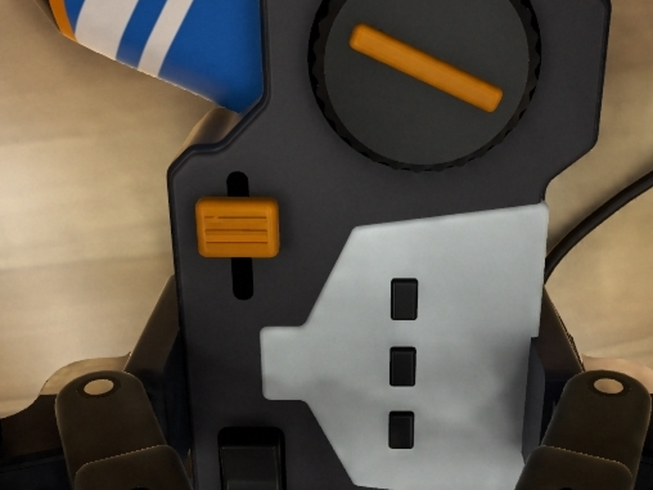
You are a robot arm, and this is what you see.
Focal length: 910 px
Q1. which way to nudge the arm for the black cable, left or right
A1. right

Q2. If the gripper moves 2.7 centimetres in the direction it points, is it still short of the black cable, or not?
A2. no

